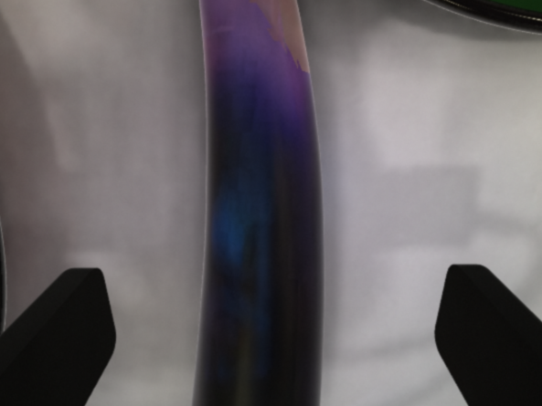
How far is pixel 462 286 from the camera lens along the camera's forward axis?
0.07 m

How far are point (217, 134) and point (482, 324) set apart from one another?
0.227 feet

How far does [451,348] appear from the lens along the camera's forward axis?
0.229 feet

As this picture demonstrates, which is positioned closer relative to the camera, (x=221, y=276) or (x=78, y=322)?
(x=78, y=322)

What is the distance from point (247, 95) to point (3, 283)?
0.08m

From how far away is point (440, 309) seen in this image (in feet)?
0.24

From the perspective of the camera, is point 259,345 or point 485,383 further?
point 259,345

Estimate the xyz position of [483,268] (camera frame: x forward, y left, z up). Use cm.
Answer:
(6.6, -4.0, -1.2)

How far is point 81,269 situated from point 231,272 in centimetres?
3.4

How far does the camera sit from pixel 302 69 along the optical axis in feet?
0.29

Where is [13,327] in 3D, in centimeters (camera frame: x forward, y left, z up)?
(5.3, 3.9, -1.9)

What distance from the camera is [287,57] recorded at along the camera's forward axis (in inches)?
3.35

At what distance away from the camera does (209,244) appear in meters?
0.10

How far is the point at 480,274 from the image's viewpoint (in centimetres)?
6.4

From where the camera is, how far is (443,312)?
0.07 m
